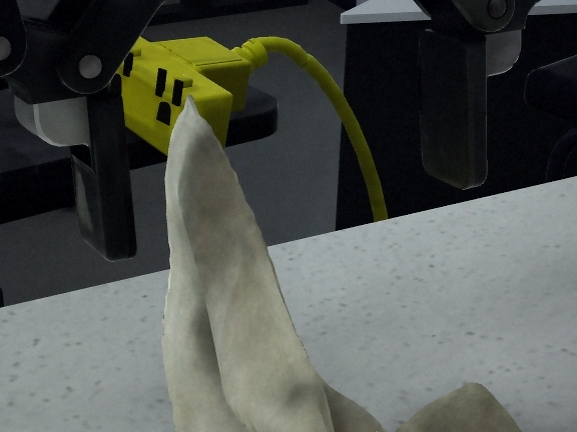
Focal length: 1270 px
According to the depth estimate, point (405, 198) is 2261mm from the camera.
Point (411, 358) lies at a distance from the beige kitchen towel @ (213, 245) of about 128mm.
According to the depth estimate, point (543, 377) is 393mm from the camera.
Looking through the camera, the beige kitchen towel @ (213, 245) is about 290mm away.
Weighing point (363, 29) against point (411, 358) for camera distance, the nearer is point (411, 358).
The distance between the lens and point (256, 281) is 282mm.
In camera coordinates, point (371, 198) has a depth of 721mm.
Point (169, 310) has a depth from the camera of 314mm.
